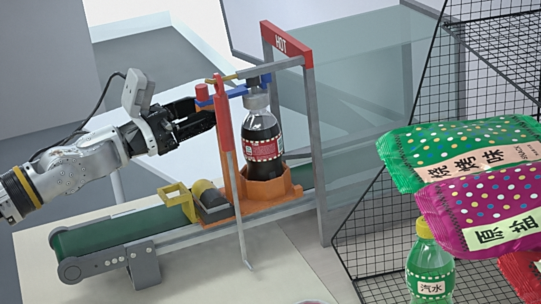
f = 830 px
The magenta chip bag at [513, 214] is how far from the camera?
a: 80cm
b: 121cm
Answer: a
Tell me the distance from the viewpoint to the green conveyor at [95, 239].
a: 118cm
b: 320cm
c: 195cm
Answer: a
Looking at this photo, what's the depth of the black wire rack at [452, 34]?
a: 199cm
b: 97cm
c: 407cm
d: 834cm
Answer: b
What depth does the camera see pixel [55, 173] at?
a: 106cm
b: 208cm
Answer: a
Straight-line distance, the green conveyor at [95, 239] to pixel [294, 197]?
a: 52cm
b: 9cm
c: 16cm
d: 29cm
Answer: d
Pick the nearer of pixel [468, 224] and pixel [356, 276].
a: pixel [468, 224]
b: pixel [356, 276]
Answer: a
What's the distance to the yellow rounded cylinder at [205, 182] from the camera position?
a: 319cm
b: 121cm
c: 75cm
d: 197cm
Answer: b
